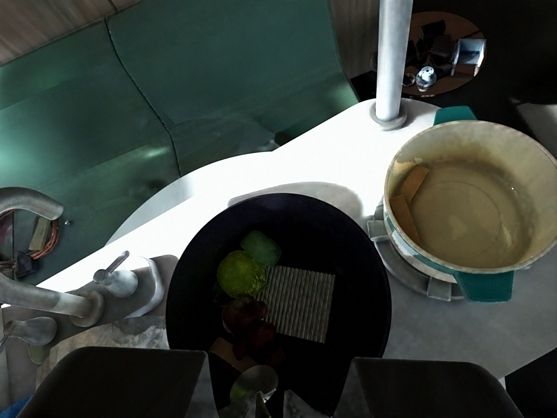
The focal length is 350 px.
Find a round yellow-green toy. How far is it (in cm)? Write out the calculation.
Location: (233, 272)
Edge pixels: (215, 306), (274, 241)
Apparent size = sqrt((274 - 215)^2 + (306 - 241)^2) = 88 px
Real size ≈ 7.8 cm
Distance = focal length * real size / apparent size = 350 * 7.8 / 88 = 31.0 cm
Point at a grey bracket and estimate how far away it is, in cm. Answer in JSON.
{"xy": [464, 50], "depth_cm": 135.6}
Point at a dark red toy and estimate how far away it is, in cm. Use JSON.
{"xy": [239, 322], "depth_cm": 27.7}
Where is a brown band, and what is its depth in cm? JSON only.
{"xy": [216, 350], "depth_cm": 27.6}
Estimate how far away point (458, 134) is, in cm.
29.7
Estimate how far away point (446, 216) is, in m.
0.315
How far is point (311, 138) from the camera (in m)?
0.413
